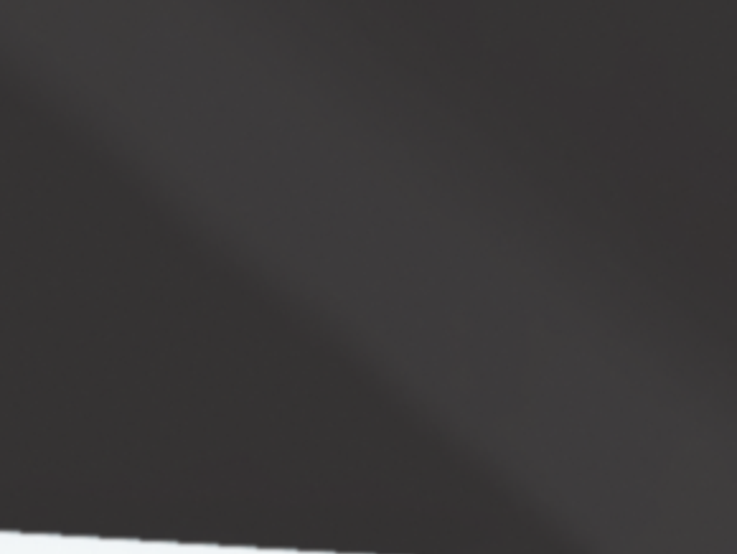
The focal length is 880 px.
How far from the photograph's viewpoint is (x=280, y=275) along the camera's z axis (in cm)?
7.3

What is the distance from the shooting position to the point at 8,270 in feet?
0.23

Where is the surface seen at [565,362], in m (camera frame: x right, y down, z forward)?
(0.017, 0.008, 0.080)

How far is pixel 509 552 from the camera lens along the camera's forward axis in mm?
84

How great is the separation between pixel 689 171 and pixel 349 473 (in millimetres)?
37

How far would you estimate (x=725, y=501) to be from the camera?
8.6cm

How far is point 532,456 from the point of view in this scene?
0.268 feet

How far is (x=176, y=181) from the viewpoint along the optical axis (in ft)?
0.23

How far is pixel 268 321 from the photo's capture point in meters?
0.07

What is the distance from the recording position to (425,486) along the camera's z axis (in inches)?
3.19

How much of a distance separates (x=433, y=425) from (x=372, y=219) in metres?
0.02

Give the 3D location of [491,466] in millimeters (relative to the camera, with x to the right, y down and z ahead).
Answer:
(11, 17, 81)

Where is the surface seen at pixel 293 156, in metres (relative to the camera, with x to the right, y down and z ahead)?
(-0.006, -0.009, 0.071)

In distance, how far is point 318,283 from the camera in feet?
0.24
